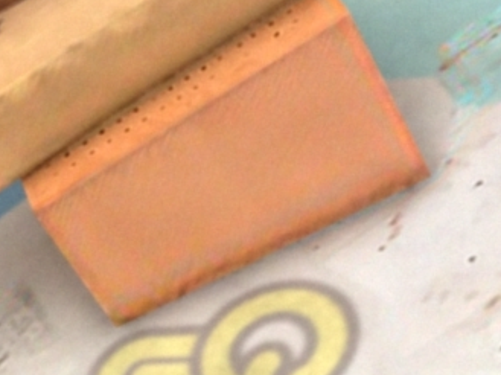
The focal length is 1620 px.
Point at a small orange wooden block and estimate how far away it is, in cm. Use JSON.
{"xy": [262, 107], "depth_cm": 46.4}
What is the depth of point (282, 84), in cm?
46.1
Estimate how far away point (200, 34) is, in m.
0.469
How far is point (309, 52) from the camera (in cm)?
45.8
